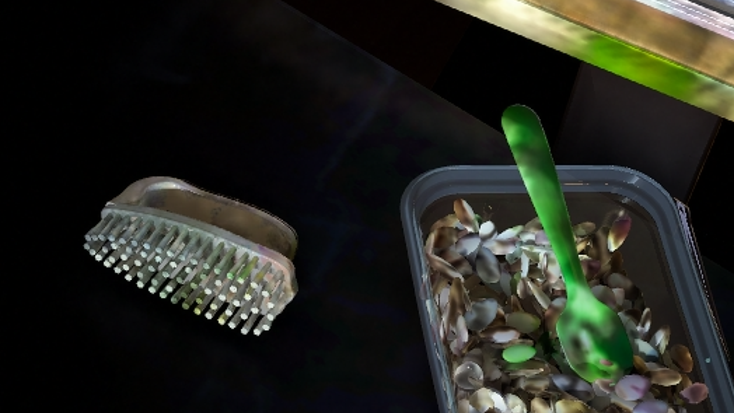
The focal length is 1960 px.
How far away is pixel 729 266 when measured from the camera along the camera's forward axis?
1.780 m

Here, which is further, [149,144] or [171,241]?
[149,144]

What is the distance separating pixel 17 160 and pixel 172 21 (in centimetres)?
13.4

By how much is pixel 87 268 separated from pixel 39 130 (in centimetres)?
9.4

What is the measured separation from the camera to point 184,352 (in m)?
0.959

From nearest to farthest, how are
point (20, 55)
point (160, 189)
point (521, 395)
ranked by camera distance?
point (521, 395) → point (160, 189) → point (20, 55)

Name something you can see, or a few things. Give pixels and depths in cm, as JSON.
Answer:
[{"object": "green spoon", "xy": [590, 336], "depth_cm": 94.5}, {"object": "white scrub brush", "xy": [198, 237], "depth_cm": 95.8}, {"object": "seed", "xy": [525, 352], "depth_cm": 93.1}]

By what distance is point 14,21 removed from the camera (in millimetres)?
1083

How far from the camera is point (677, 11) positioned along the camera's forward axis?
108.6 centimetres

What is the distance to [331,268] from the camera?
1005 mm

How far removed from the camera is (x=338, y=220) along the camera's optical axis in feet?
3.364

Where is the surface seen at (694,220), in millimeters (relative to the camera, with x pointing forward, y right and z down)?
(1771, 296, 13)

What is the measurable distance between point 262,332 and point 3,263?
134 millimetres

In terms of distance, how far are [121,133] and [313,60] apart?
0.122 metres

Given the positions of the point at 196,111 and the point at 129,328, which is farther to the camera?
the point at 196,111

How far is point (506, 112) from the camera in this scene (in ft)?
3.223

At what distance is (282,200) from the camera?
1.029 m

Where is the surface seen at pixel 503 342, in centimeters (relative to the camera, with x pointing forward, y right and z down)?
(93.5, 6.5, 6.5)
